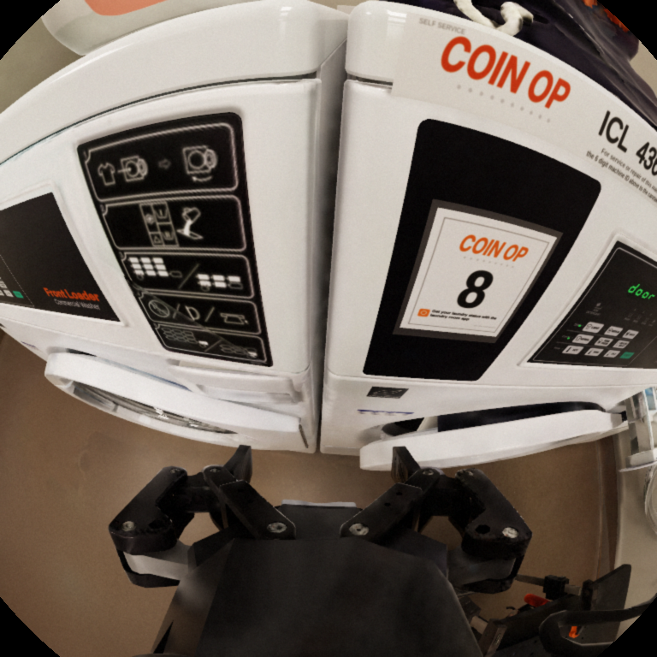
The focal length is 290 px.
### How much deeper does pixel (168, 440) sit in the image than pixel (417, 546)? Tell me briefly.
Just about 93.6 cm.

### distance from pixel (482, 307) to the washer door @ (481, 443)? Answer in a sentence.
They're about 24.3 cm apart.

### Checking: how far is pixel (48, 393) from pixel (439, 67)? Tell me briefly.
Approximately 187.3 cm.

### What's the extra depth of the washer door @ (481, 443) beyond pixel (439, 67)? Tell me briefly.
Something like 24.8 cm.

